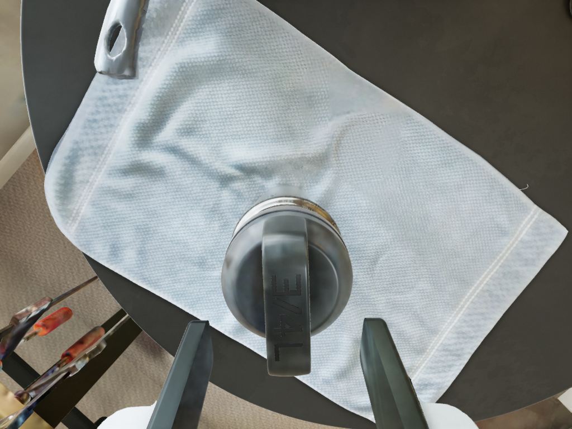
the frying pan at column 122, row 67 observed depth: 11.2in
camera depth of the black lid at column 276, row 275: 4.6in
closer to viewer pixel column 8, row 379 vs pixel column 492, row 376: Pixel column 492, row 376
